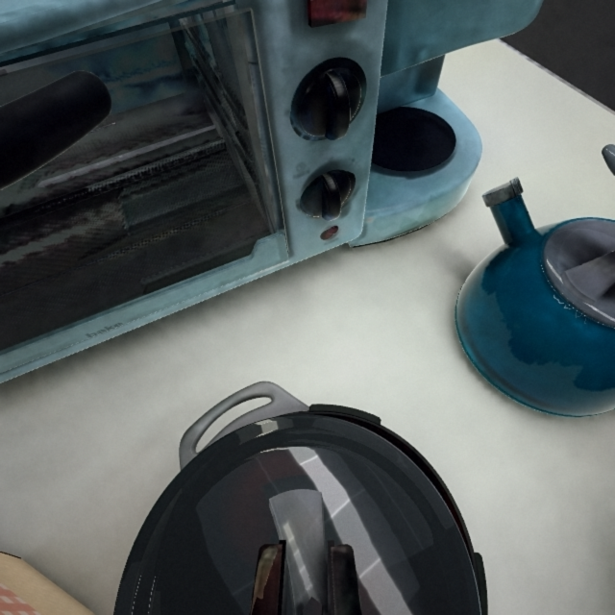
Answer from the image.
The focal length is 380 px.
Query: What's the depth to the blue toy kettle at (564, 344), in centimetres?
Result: 20
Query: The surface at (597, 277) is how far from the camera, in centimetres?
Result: 19
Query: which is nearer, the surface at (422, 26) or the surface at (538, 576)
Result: surface at (422, 26)
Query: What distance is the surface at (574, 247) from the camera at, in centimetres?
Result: 21
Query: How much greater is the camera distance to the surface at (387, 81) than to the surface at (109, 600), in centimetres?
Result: 10
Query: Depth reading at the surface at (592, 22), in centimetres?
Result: 69
